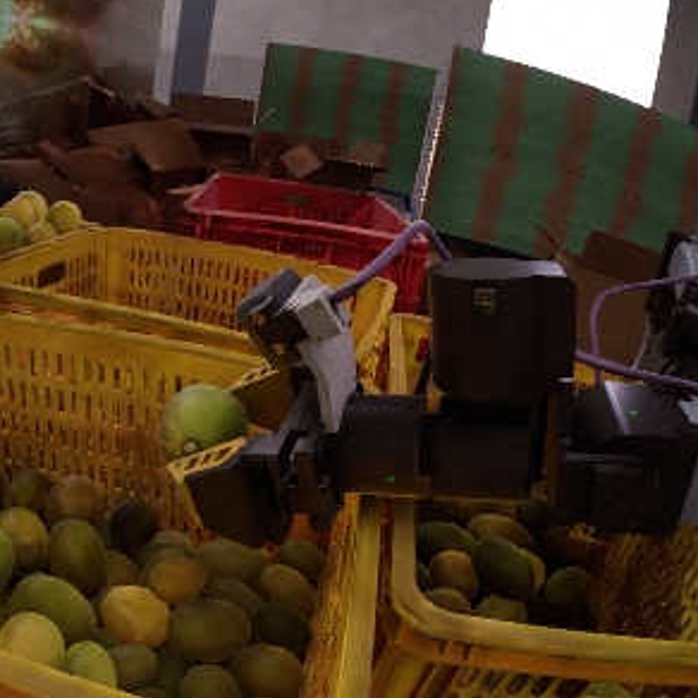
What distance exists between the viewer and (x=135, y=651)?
14.71 inches

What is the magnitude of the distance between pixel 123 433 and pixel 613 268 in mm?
1525

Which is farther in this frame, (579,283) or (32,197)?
(579,283)

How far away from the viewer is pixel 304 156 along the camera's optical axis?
5.185 feet

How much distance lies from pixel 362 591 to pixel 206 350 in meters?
0.286

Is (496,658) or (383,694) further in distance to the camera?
(383,694)

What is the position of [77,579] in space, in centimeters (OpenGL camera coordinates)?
(-23.0, -19.3, -41.6)

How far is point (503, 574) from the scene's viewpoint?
0.543 metres

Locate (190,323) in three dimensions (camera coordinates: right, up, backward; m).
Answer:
(-0.153, 0.026, -0.536)

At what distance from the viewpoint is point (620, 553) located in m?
0.608

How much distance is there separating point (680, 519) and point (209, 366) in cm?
38.4

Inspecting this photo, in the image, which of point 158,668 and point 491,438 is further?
point 158,668

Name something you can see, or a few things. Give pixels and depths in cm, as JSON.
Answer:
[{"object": "dark green mango", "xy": [486, 558], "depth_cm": 56.0}]

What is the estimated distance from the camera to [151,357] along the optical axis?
1.606 ft

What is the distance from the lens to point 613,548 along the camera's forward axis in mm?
628

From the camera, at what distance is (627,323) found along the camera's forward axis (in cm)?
166.4

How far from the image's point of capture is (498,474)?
0.895 ft

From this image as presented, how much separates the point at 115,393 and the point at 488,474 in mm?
372
